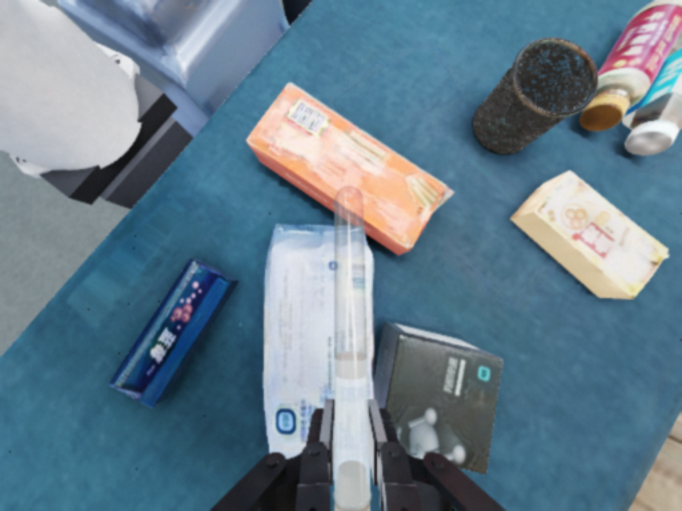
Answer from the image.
Q: What's the distance from the claw tips to the yellow box seen at (x=624, y=256) in centimeters? No need to be exact.
A: Roughly 36 centimetres
Q: How far must the end effector travel sideways and vertically to aim directly at the orange box seen at (x=385, y=182) in centimeters? No need to be exact.
A: 4 centimetres to the right; 18 centimetres up
Q: up or down, gripper frame, gripper line to the black mesh pen holder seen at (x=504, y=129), how far
(Unit: centimeters) No need to be exact.
A: 25 centimetres up
Q: How far must the fingertips go to be at the dark blue long box seen at (x=204, y=298) in centimeters? No need to be exact.
A: Roughly 22 centimetres
